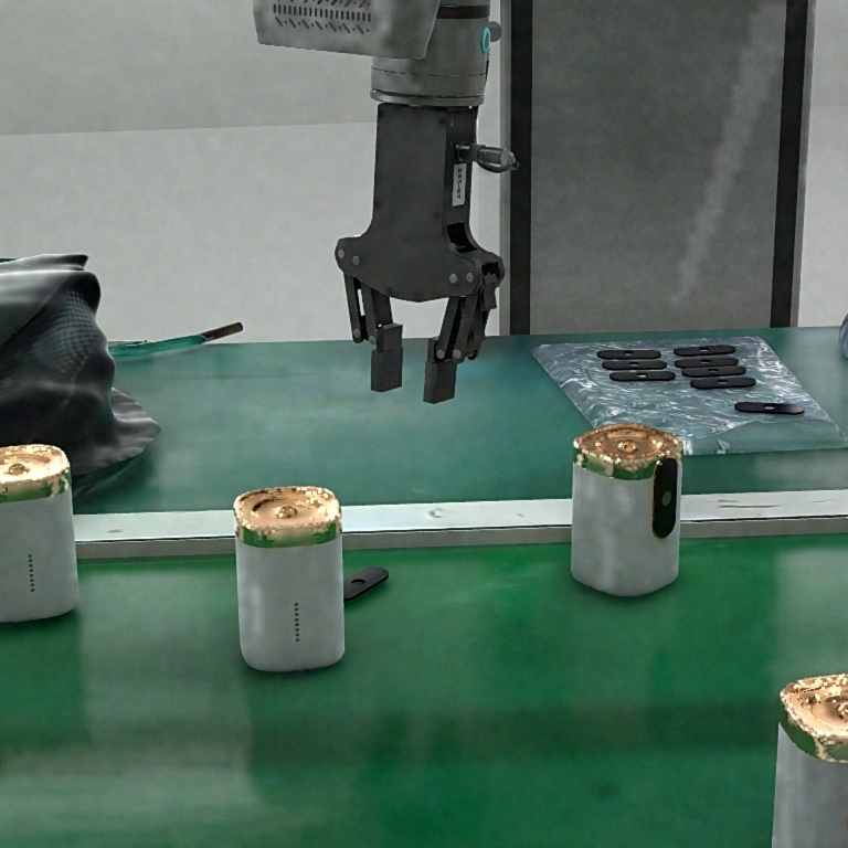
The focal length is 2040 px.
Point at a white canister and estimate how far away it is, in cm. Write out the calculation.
Pixel: (296, 636)
Edge pixels: (286, 487), (295, 671)
Apparent size = sqrt((295 - 286)^2 + (671 - 487)^2) = 184 px
Actual size ≈ 8.7 cm
Depth = focal length * actual size / apparent size = 2040 * 8.7 / 184 = 96.5 cm
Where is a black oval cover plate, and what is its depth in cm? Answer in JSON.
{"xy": [375, 574], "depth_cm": 104.7}
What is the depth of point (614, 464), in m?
1.003
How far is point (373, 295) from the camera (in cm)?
103.9
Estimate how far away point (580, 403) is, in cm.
127.2
